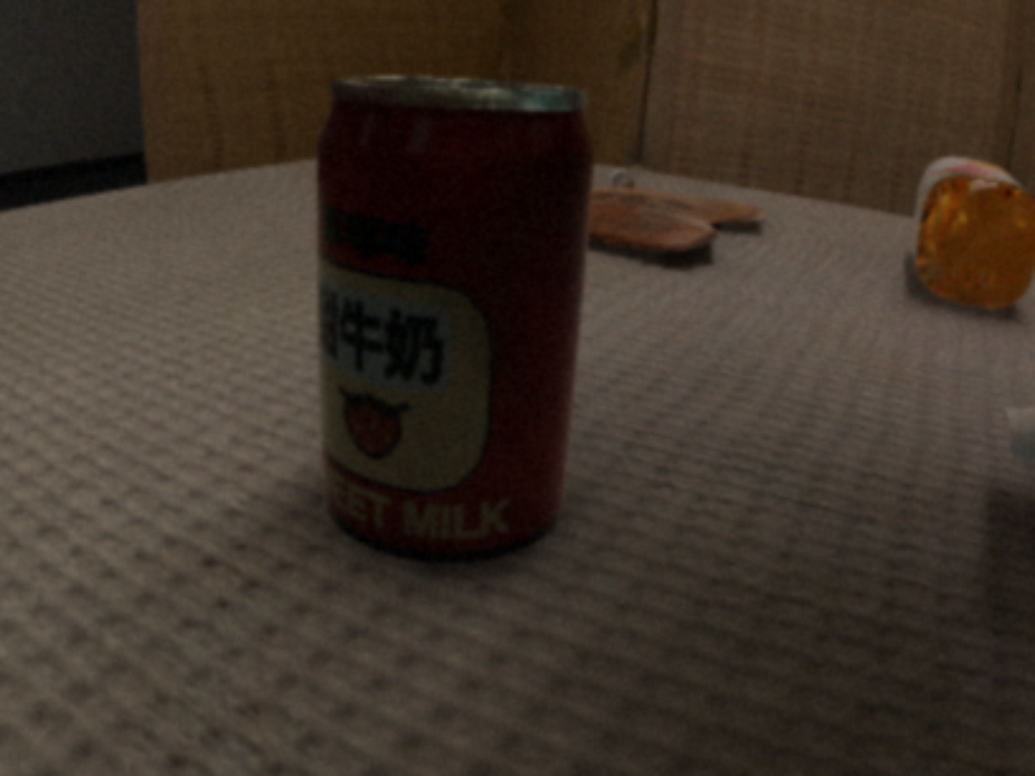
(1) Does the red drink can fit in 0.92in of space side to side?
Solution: Nope.
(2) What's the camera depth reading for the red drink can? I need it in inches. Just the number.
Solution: 5.8
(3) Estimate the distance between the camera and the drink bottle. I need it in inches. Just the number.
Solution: 14.0
